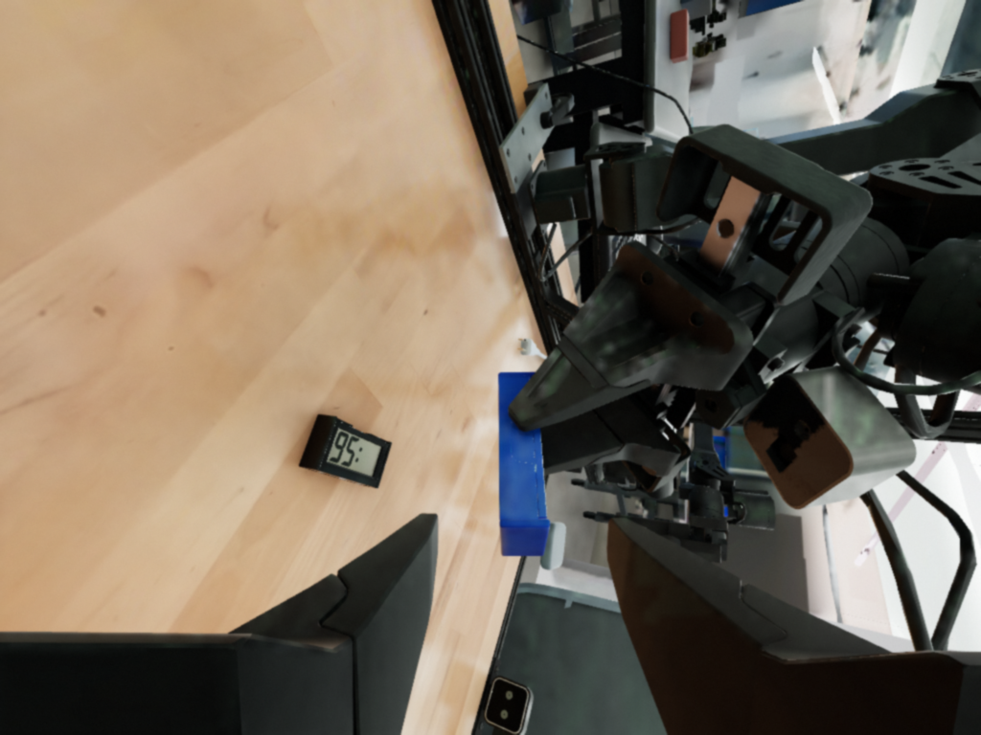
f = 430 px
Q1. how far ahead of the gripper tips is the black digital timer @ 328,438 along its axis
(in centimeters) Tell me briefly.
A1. Something like 15.5 cm.

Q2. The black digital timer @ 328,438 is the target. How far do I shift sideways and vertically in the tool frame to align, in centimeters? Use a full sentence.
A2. It's 10.7 cm to the left and 2.5 cm down in the gripper's frame.

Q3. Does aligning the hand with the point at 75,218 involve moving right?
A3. no

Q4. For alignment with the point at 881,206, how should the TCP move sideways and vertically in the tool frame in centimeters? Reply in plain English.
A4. Needs 18.9 cm to the right and 10.5 cm up to point at the point at 881,206.

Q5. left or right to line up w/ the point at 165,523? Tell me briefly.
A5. The point at 165,523? left.

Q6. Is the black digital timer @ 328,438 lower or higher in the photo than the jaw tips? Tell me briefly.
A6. The black digital timer @ 328,438 is higher in the photo.

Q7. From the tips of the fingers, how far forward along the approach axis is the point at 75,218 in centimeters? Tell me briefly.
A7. Something like 7.5 cm.

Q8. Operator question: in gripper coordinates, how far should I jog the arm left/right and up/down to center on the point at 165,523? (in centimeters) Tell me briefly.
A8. Shift 15.7 cm to the left and 4.3 cm down.

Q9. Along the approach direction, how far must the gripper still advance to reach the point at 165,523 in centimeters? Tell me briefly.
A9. 8.8 cm along the approach axis.

